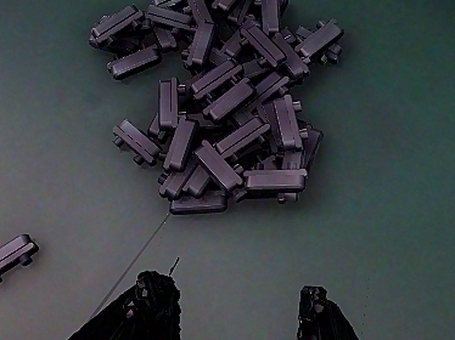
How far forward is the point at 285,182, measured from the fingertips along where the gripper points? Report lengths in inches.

2.1

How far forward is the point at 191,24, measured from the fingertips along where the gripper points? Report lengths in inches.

3.7

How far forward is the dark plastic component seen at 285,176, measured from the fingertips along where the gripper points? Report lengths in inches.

2.1

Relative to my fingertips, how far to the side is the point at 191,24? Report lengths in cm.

left 2.2

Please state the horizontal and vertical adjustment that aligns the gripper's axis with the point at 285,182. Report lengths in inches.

right 0.1 and down 0.5

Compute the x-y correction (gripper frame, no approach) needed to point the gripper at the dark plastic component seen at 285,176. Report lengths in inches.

right 0.1 and down 0.4

